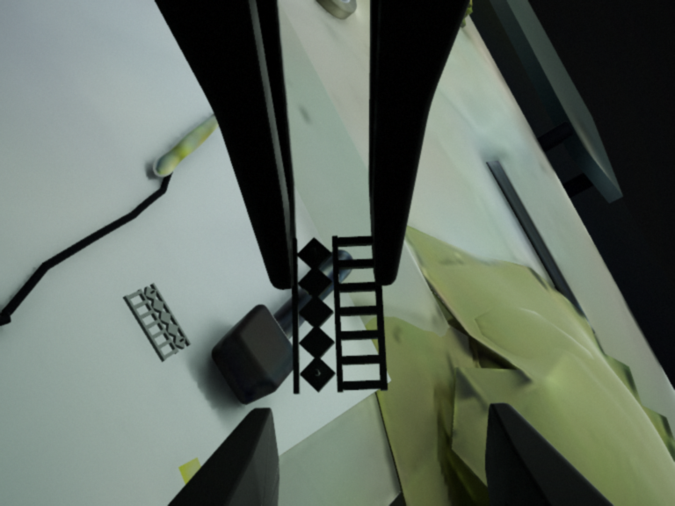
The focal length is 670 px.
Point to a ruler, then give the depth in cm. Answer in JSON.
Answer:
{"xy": [509, 190], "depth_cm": 83.2}

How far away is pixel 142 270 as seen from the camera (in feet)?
0.863

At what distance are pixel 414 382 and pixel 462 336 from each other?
9.5cm

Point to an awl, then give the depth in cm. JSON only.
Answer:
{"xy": [198, 138], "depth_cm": 31.8}

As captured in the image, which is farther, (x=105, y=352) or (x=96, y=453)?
(x=105, y=352)

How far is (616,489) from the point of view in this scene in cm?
39.6

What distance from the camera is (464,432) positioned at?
37.1 centimetres

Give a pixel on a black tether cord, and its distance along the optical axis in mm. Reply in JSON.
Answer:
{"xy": [163, 187], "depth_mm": 291}

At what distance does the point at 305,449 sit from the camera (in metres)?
0.289

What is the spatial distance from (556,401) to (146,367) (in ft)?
0.919

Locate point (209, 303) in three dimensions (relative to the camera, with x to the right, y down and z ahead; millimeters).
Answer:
(-54, 21, 283)

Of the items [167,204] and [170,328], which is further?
[167,204]

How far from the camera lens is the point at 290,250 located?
4.62 inches

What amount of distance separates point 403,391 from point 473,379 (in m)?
0.053

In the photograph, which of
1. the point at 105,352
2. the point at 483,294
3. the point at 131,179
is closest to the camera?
the point at 105,352

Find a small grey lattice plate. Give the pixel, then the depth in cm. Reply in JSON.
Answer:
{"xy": [154, 306], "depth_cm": 25.6}

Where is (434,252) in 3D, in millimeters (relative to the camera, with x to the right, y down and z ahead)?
(79, 0, 544)

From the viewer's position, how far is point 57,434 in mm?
205

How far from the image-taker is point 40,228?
23.5 centimetres

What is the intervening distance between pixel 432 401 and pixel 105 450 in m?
0.215

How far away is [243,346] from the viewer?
25.9cm

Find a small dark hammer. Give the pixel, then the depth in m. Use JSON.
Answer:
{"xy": [264, 345], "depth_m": 0.268}
